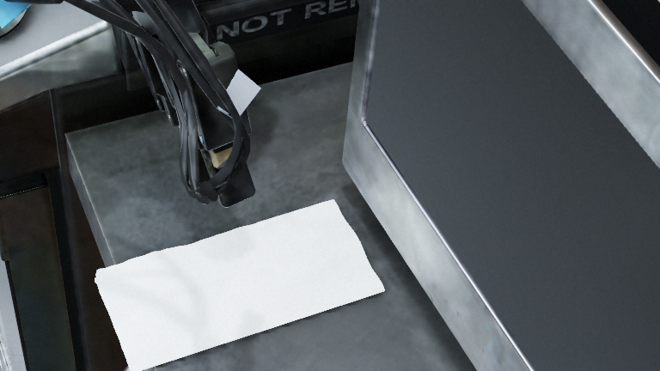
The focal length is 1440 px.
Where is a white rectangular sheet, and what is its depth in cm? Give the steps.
Position in the image: (196, 296)
Opposite edges: (112, 322), (360, 242)
Size in pixels = sqrt((360 - 112)^2 + (322 - 242)^2) = 261 px
True size ≈ 15.7 cm
Distance from the camera = focal length * true size / size in pixels = 1440 * 15.7 / 261 = 86.6 cm
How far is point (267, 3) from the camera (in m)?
0.920
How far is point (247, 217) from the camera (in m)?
0.893
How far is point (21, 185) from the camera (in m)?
0.973
